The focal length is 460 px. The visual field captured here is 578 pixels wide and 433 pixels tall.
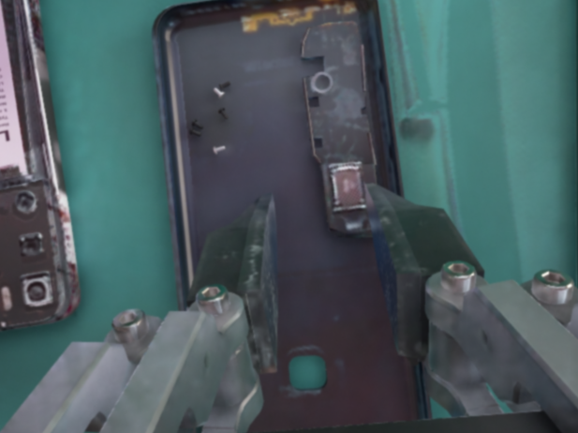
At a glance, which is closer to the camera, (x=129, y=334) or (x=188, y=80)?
(x=129, y=334)

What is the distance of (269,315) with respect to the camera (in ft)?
0.300

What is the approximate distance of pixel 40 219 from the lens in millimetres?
155

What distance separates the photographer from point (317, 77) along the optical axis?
0.155 meters

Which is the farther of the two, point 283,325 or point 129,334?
point 283,325

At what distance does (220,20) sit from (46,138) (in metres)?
0.073

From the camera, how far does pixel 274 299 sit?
104mm

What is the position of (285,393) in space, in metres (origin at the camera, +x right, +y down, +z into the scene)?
(-0.001, 0.059, 0.155)

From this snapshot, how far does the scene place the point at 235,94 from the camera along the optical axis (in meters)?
0.160

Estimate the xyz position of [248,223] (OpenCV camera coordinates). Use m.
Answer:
(-0.010, 0.002, 0.110)

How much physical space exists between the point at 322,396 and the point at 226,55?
0.121 metres

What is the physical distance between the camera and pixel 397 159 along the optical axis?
147 mm

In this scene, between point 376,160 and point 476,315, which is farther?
point 376,160

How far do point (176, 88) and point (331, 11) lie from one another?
6.0cm

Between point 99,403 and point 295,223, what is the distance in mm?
104

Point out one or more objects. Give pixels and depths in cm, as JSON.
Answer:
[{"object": "black cover plate", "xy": [345, 170], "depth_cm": 15.2}]

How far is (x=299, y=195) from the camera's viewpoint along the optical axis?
15.7 centimetres

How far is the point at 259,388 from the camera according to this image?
3.28 inches
